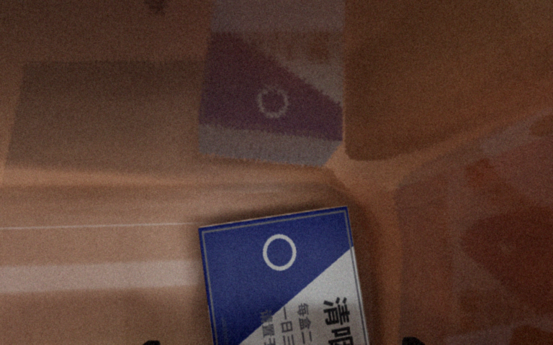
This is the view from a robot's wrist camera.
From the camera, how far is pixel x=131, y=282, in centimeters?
Its depth is about 14.4 centimeters.
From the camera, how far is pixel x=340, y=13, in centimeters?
Its depth is about 4.8 centimeters.
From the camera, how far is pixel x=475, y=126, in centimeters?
Its depth is about 8.1 centimeters.
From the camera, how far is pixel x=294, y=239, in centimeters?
Its depth is about 12.8 centimeters.
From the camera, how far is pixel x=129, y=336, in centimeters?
Its depth is about 14.2 centimeters.
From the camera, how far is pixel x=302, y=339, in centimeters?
Its depth is about 12.5 centimeters.
